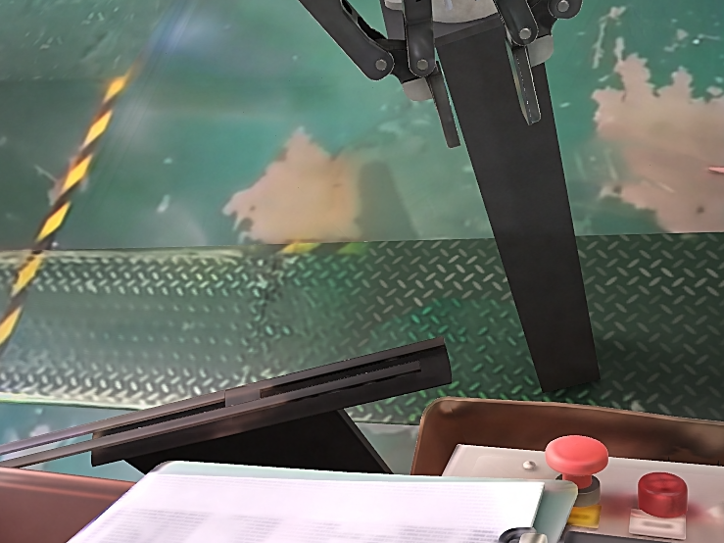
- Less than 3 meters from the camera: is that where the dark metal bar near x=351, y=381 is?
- yes
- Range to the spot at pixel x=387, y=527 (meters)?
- Roughly 0.532 meters.
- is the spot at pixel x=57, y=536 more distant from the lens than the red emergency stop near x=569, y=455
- yes
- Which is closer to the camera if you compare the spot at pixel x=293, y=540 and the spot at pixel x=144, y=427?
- Closer: the spot at pixel x=293, y=540
